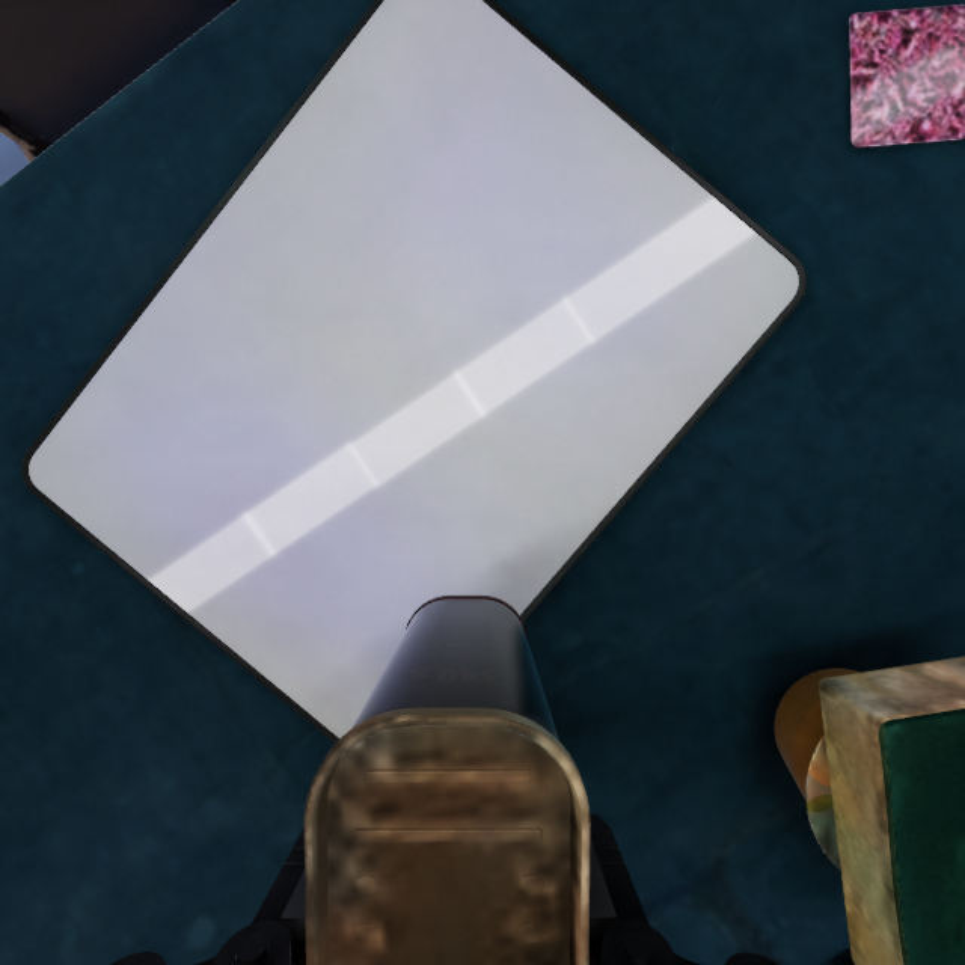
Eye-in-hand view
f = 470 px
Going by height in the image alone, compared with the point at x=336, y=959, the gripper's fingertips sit higher.
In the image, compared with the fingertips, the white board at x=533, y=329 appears higher.
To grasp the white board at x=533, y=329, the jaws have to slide right.
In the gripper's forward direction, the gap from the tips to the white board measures 9.7cm.
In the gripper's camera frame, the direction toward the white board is up.
